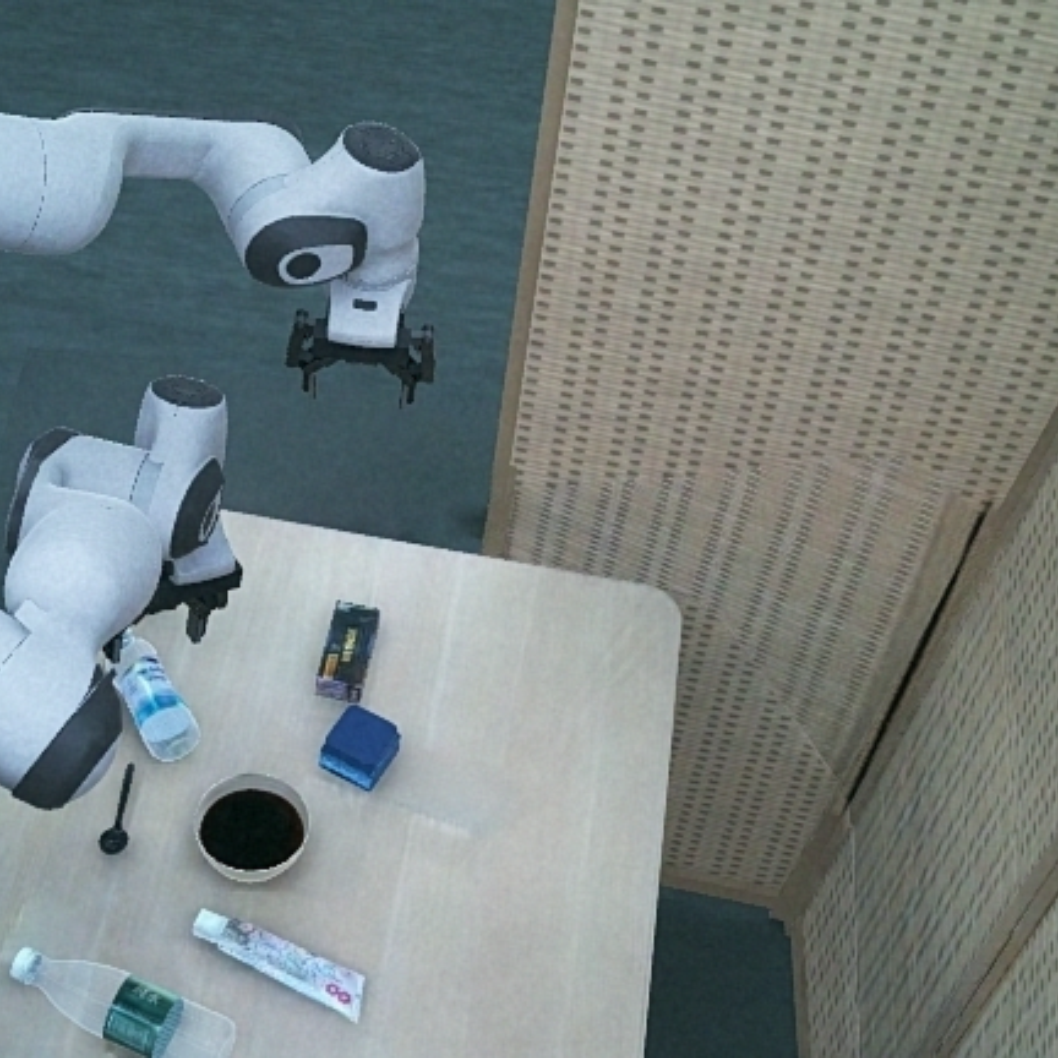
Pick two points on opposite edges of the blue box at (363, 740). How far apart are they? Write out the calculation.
Actual size ≈ 7.5 cm
Edge pixels: (343, 778), (377, 715)
Size in pixels = √((377 − 343)² + (778 − 715)²) = 72 px
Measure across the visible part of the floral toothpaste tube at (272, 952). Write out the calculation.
Actual size ≈ 15.0 cm
Edge pixels: (225, 927), (359, 999)
Size in pixels = √((359 − 225)² + (999 − 927)²) = 152 px
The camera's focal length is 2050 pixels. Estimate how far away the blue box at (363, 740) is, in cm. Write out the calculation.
Distance from the camera = focal length × actual size ÷ size in pixels = 2050 × 7.5 ÷ 72 = 213.5 cm
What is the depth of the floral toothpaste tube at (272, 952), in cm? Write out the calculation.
Distance from the camera = focal length × actual size ÷ size in pixels = 2050 × 15.0 ÷ 152 = 202.3 cm
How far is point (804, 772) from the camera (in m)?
2.686
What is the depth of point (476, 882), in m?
2.118
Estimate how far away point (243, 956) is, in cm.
201.1
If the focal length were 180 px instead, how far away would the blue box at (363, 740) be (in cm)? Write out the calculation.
Distance from the camera = focal length × actual size ÷ size in pixels = 180 × 7.5 ÷ 72 = 18.8 cm
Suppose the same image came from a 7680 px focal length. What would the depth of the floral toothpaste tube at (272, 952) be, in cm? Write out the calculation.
Distance from the camera = focal length × actual size ÷ size in pixels = 7680 × 15.0 ÷ 152 = 757.9 cm
